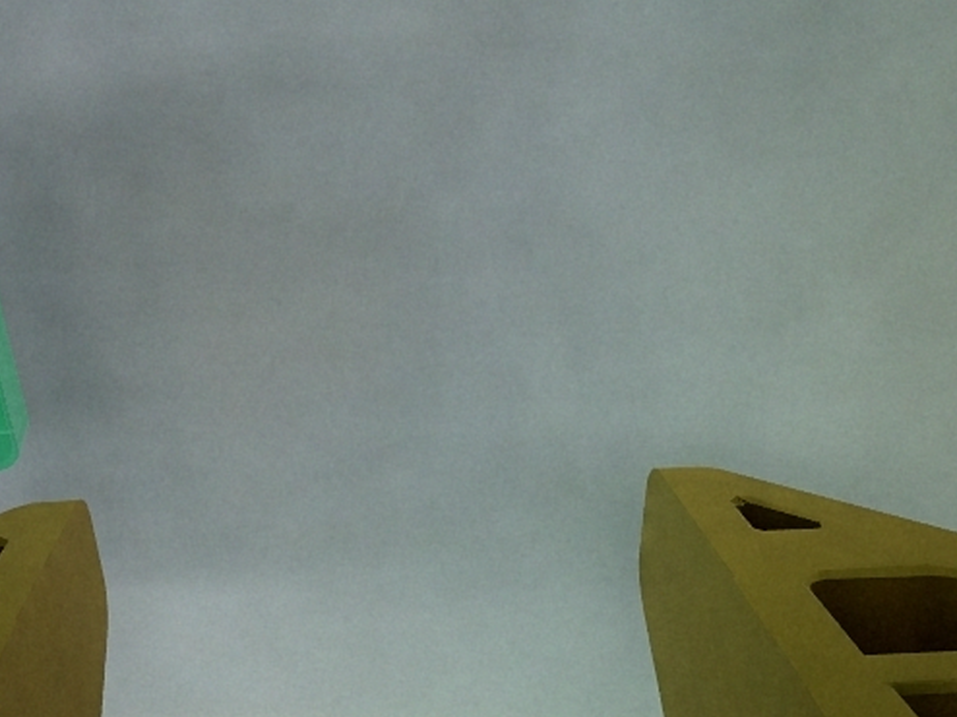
How do I reposition the tool tip sideways and up or down so it's aimed at point <665, 249>?
A) 31 millimetres to the right and 9 millimetres up B) 31 millimetres to the left and 9 millimetres up
Answer:
A)
Tell me how much farther the gripper must advance to line up with point <870, 216>.
A) 40 millimetres B) 27 millimetres
Answer:
B)
lateral offset of point <870, 216> from the gripper fingers?
A) 51 millimetres to the left B) 51 millimetres to the right
Answer:
B)
How much reach is still needed along the approach axis to get level with point <665, 249> in millimeters?
Answer:
27 millimetres
Where is point <870, 216> vertically relative to where my hand is pointing, in the wrist camera image in millimeters?
Answer:
12 millimetres up
